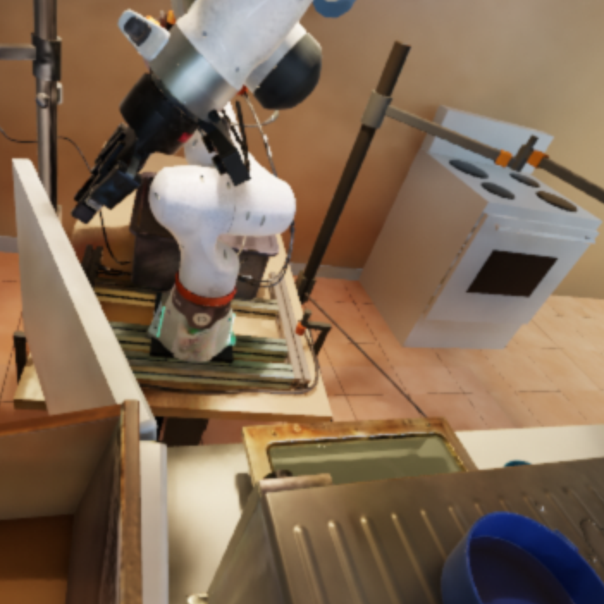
In this picture, how far from the camera is point (382, 401) (mm)?
2236 mm.
Camera-to-point (592, 513) range (mm)?
449 mm.
Looking at this photo, what's the depth of point (81, 203) (mm)?
498 mm.
